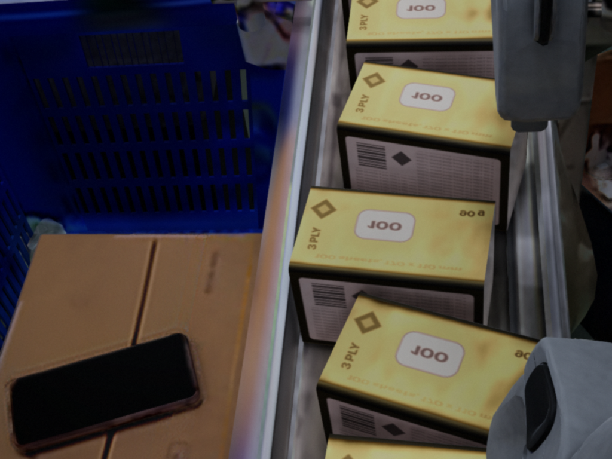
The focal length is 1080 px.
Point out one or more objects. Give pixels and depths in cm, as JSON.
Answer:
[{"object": "black phone", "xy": [94, 379], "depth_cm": 96.7}, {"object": "blue basket", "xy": [24, 160], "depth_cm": 138.3}]

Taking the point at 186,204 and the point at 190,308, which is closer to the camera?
the point at 190,308

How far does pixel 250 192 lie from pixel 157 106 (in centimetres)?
64.9

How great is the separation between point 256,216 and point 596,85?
726mm

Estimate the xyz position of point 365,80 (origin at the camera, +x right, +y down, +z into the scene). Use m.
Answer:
(0.041, -0.103, 0.745)

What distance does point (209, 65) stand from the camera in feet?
4.24

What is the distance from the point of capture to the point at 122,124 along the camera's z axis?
1.51 m

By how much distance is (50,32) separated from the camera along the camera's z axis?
128.6cm

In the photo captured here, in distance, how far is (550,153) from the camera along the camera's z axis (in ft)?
2.43

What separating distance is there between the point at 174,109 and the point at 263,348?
0.68m

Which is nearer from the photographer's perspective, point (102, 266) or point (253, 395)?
point (253, 395)

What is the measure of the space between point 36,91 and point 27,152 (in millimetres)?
87

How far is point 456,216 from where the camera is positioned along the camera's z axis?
0.66m

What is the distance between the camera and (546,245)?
674 millimetres

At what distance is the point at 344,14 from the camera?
0.87 metres

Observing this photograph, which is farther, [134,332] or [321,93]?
[134,332]

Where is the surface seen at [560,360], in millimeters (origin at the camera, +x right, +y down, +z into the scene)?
(86, 44, 364)

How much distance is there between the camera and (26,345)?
1.01 m
